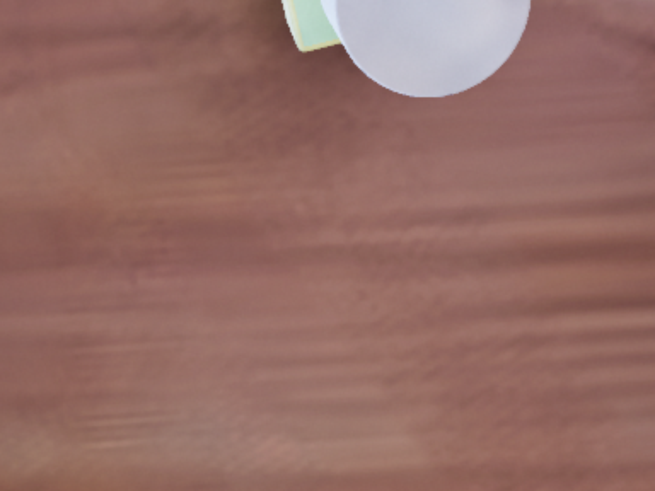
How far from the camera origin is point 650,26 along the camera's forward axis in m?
0.286

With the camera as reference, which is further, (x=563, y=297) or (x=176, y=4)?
(x=563, y=297)

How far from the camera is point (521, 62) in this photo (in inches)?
11.24

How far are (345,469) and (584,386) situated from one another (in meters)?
0.052

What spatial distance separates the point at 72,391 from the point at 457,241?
0.083m

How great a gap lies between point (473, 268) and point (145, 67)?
7.6cm

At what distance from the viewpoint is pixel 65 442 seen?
0.985ft

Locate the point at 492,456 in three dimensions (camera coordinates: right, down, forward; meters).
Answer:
(0.034, 0.044, 0.309)

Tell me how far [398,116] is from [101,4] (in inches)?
2.37

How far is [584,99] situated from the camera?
0.947 ft

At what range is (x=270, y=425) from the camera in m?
0.303

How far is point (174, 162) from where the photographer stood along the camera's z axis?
0.285 meters

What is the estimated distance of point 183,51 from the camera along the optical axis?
279 millimetres

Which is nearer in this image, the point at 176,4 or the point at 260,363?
the point at 176,4

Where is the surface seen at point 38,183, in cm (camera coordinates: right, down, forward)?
(-5.6, -1.2, 28.4)

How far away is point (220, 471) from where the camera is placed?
0.305m
